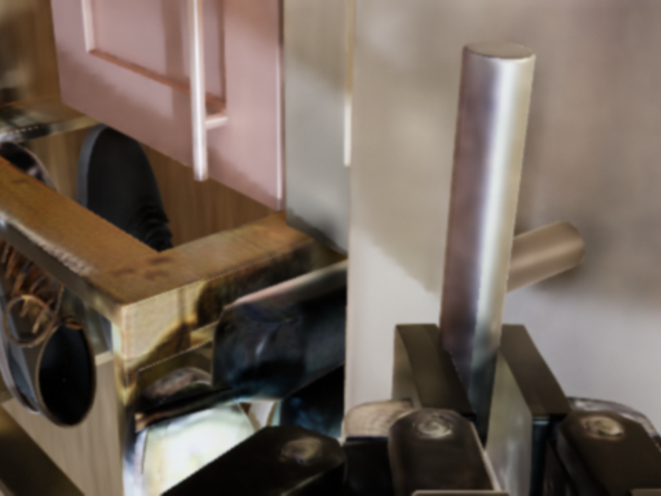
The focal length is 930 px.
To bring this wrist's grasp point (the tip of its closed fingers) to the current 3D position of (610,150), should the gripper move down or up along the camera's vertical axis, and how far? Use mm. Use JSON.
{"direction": "up", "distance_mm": 40}

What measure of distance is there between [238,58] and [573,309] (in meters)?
0.46

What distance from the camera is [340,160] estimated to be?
0.55m

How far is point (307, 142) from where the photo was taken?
1.867 ft

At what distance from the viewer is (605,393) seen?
0.17 meters

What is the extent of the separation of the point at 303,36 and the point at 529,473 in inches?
17.34

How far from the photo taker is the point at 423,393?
0.457 ft

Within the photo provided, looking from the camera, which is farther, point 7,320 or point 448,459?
point 7,320

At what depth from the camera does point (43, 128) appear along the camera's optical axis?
0.83 m

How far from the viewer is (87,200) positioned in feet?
2.87

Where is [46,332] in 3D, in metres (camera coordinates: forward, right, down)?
(0.804, -0.247, 0.074)

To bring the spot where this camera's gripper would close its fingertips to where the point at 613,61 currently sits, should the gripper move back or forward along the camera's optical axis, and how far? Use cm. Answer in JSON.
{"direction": "back", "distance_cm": 1.9}

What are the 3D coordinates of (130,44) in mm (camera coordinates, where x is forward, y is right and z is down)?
(713, -154, -157)

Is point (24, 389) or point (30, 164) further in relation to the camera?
point (24, 389)

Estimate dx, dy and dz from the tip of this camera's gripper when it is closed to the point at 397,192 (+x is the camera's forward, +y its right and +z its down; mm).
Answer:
(28, -8, -36)

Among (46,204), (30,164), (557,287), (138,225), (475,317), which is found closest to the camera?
(475,317)

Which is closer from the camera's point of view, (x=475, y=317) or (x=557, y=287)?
(x=475, y=317)

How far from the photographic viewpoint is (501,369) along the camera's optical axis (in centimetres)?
15.4

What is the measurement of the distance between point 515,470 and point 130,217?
2.463 ft

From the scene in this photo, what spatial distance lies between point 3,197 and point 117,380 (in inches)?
7.89

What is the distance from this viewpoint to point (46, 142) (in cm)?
93.7

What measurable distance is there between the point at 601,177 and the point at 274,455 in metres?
0.08

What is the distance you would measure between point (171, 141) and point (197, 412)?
24.7 cm

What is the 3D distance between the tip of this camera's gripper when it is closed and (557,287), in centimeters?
2.6

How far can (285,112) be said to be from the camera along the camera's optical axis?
1.894 feet

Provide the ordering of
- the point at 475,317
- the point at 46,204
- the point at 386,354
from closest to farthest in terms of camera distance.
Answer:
the point at 475,317
the point at 386,354
the point at 46,204

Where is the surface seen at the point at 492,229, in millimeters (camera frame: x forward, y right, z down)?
(143, 25, -3)
